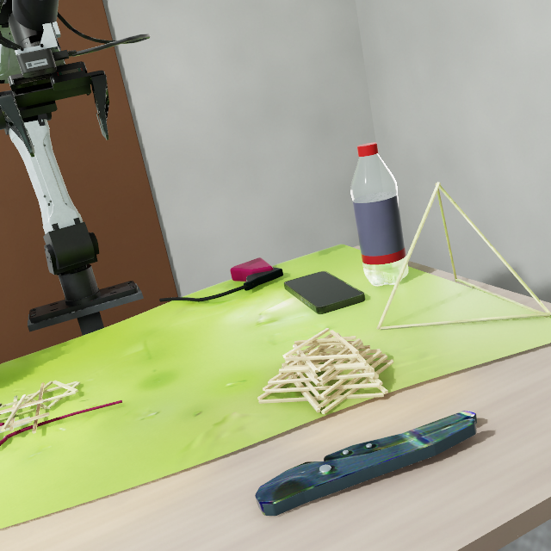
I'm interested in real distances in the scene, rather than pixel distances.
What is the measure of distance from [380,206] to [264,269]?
10.61 inches

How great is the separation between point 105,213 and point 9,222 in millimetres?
382

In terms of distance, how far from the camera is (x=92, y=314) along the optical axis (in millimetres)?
1149

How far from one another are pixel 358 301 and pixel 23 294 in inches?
81.21

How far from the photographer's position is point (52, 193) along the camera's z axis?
1.078 metres

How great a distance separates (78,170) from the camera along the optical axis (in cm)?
255.4

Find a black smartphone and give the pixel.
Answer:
(334, 297)

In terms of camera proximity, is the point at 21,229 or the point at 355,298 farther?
the point at 21,229

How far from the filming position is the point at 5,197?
2476 millimetres

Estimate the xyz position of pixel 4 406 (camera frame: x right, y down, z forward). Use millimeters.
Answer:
(-342, 166, 771)

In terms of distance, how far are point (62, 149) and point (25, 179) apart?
7.61 inches

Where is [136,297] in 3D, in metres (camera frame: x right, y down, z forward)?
(-0.263, 0.041, 1.153)

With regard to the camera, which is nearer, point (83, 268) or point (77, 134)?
point (83, 268)

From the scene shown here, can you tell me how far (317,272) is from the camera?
1035mm

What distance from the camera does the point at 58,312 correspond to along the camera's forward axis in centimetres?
111.4

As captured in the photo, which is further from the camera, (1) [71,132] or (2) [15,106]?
(1) [71,132]

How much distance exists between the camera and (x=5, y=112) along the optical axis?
800 millimetres

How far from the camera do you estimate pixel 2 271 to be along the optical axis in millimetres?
2528

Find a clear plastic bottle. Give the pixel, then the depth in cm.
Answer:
(370, 225), 90.4 cm
